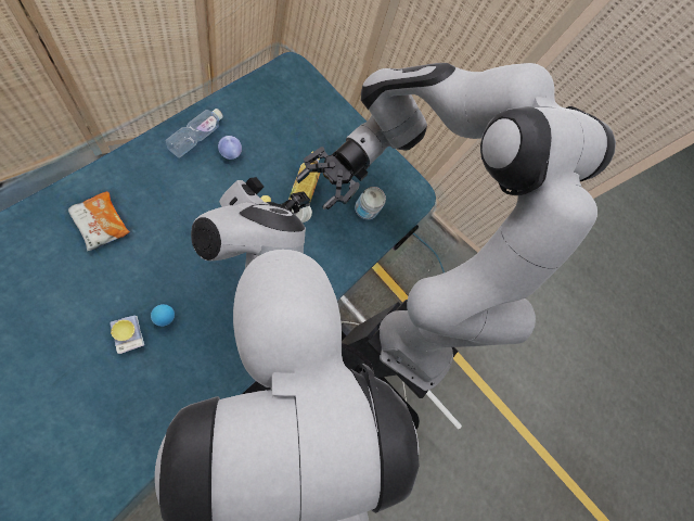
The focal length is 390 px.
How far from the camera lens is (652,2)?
3.270 feet

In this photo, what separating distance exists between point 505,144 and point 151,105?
1.567 m

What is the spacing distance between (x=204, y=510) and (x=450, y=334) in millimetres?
537

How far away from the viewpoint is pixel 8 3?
106.4 centimetres

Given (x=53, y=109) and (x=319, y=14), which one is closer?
(x=53, y=109)

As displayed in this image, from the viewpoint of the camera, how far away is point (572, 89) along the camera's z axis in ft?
4.114

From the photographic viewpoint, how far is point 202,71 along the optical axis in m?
1.535

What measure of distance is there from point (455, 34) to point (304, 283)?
133.5 centimetres

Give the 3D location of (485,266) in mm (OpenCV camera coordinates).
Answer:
(229, 10, 647)

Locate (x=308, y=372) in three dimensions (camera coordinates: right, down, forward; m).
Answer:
(-0.033, 0.096, 0.333)

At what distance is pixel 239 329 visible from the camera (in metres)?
0.349

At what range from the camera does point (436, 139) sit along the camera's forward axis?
173.7 cm

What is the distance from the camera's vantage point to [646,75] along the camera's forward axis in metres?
1.107

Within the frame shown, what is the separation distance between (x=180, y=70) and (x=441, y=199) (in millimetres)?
1292

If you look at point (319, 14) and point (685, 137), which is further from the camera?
point (319, 14)

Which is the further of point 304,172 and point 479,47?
point 479,47

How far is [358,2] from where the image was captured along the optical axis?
1.490 meters
